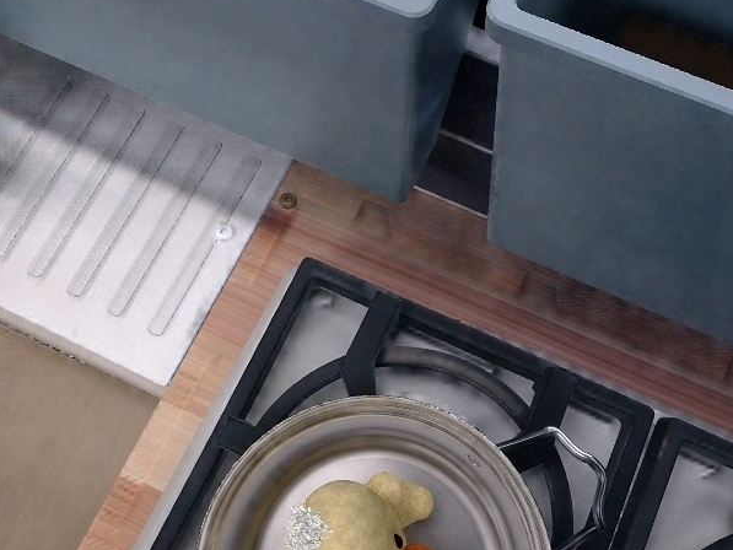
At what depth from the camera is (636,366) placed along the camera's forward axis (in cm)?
28.7

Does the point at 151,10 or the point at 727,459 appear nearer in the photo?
the point at 151,10

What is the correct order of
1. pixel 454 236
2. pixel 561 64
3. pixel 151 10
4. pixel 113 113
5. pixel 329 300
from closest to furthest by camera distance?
pixel 561 64, pixel 151 10, pixel 329 300, pixel 454 236, pixel 113 113

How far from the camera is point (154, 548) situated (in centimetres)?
24.6

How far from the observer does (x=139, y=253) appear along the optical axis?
305 mm

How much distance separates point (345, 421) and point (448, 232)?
0.105m

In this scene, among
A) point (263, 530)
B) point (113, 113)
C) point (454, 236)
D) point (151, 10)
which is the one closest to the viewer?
point (151, 10)

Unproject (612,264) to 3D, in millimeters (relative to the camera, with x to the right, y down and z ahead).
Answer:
(72, -3, 224)

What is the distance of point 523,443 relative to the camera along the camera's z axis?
0.728ft

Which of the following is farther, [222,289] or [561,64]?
[222,289]

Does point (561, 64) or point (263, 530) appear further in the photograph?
point (263, 530)

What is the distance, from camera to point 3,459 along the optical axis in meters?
0.370

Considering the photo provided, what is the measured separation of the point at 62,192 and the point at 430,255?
152 mm

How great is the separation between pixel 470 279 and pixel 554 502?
0.304 feet

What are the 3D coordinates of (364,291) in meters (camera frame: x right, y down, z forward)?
(-0.001, 0.006, 0.275)

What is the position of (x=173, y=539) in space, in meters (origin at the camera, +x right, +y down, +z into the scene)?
(-0.063, 0.086, 0.247)

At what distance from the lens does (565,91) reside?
0.154 metres

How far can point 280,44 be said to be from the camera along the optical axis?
18.8 cm

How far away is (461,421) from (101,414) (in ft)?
0.740

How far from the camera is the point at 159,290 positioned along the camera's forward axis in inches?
11.79

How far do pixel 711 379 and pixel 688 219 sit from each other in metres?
0.130

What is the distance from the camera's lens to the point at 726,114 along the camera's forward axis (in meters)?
0.134

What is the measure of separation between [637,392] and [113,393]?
247 mm
